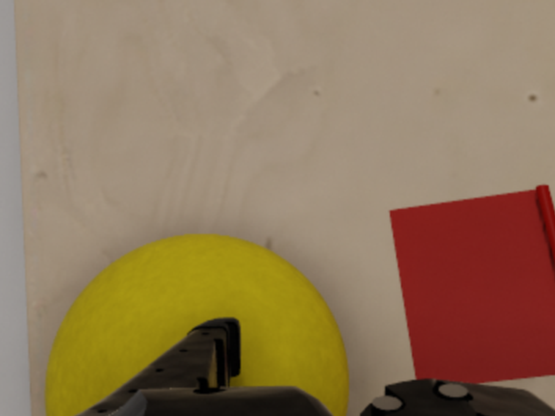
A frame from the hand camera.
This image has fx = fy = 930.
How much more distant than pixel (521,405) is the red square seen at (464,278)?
12.1 cm
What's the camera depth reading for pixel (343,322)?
24.6 cm
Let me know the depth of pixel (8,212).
28.1 cm
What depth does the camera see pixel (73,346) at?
22.7 cm
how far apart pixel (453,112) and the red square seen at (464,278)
4.8 cm
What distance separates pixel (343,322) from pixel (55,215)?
8.8 cm
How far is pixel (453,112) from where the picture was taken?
25.9 cm
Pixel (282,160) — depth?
26.1 cm
